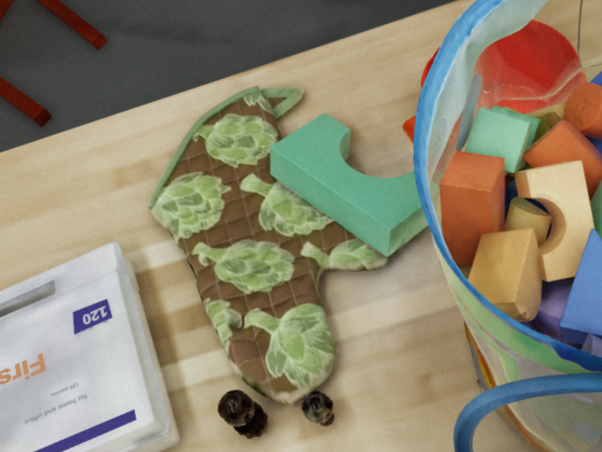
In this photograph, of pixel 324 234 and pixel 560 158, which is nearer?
pixel 560 158

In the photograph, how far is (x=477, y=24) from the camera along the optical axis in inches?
24.30

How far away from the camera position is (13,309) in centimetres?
91.2

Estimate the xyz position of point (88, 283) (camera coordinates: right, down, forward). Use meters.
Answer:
(-0.194, 0.053, 0.875)

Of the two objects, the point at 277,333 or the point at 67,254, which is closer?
the point at 277,333

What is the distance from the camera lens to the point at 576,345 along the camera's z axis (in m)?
0.620

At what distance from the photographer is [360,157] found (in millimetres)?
937

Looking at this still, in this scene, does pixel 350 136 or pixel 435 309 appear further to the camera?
pixel 350 136

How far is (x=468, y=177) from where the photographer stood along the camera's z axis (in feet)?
2.098

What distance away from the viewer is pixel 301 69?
1.008 metres

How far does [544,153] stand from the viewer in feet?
2.179

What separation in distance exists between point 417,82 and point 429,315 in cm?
25.5

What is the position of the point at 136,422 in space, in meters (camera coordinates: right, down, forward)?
(-0.135, 0.162, 0.788)

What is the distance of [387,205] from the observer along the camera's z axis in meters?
0.842

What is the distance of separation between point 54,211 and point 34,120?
1.443 metres

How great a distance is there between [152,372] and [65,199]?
0.258 m

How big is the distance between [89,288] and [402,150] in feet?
1.065

